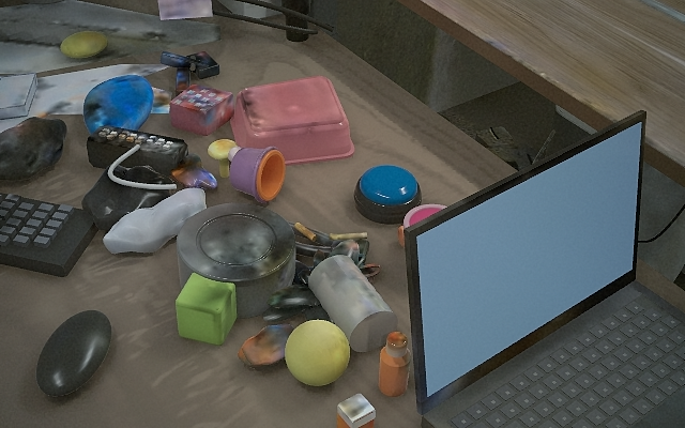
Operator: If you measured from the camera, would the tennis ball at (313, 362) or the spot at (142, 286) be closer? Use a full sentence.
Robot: Of the tennis ball at (313, 362) and the spot at (142, 286), the lower depth value goes to the tennis ball at (313, 362).
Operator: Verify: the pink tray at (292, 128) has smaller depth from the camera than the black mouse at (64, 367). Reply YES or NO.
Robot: NO
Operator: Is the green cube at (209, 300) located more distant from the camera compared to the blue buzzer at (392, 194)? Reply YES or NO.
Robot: NO
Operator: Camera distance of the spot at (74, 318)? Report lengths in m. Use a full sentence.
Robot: The distance between the camera and the spot at (74, 318) comes out to 1.009 m.
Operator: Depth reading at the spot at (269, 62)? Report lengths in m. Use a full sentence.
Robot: From the lens, the spot at (269, 62) is about 1.482 m away.
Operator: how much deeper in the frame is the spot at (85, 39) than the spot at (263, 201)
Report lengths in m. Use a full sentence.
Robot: Taking the spot at (263, 201) as the reference, the spot at (85, 39) is farther away by 0.253 m.
